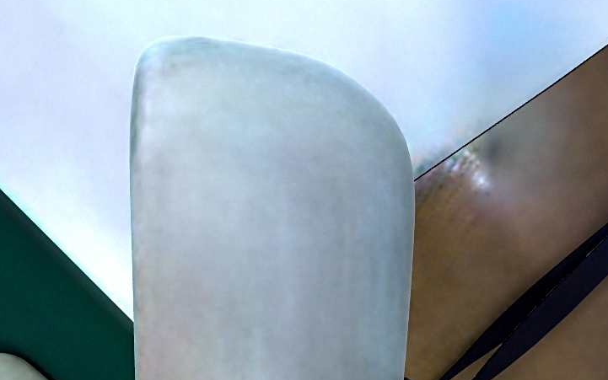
* **the white capsule at pixel <291, 306> depth:** 0.086m
* **the black tweezers at pixel <559, 299> depth:** 0.217m
* **point <391, 134> depth:** 0.090m
* **point <548, 169> depth:** 0.217m
* **point <293, 355> depth:** 0.088m
* **point <314, 365> depth:** 0.090m
